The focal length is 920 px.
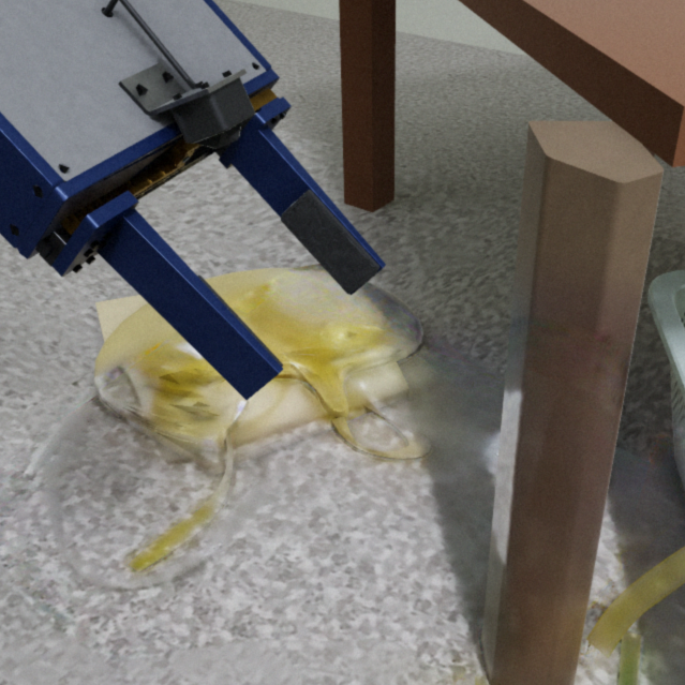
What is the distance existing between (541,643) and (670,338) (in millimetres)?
284

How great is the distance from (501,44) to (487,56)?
5.0 cm

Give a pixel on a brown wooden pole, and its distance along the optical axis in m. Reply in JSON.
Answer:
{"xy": [575, 419], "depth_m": 0.505}

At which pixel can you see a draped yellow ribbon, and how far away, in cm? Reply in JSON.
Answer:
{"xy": [606, 638], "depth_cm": 60.2}

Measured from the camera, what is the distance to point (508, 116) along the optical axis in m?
1.618

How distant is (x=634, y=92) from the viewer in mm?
470

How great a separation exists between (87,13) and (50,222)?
10.3 centimetres

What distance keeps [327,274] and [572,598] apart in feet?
2.038

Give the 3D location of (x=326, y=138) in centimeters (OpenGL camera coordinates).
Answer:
(-2.7, 34.2, -155.4)

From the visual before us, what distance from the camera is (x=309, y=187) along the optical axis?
438 millimetres

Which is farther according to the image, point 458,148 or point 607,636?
point 458,148

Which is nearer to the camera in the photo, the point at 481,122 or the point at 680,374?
the point at 680,374

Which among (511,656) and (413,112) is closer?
(511,656)

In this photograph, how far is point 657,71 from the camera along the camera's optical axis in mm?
469

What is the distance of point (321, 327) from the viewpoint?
3.301ft

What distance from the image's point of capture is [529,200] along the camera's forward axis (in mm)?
500

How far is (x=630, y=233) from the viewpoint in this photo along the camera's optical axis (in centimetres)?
44.7

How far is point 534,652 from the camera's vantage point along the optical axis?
0.607 meters

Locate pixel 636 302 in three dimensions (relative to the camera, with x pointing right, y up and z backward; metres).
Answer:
(0.151, 0.020, -0.473)
